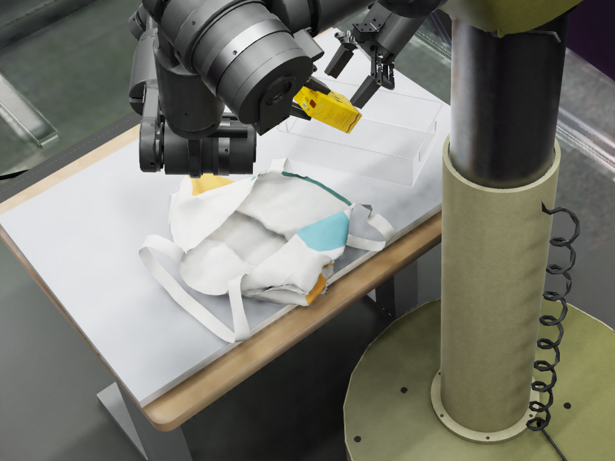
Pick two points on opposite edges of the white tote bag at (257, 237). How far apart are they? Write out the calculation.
True size ≈ 31.4 cm
Edge pixels: (185, 310), (315, 180)
Apparent size = √((315 - 185)² + (310 - 180)²) = 184 px
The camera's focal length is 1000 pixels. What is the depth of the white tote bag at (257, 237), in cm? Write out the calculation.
Depth = focal length · true size / apparent size = 1000 · 31.4 / 184 = 170.7 cm
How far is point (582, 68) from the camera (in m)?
2.928
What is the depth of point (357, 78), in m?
1.969
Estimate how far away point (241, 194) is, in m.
1.667
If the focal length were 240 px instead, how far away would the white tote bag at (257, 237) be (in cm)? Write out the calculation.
Depth = focal length · true size / apparent size = 240 · 31.4 / 184 = 41.0 cm
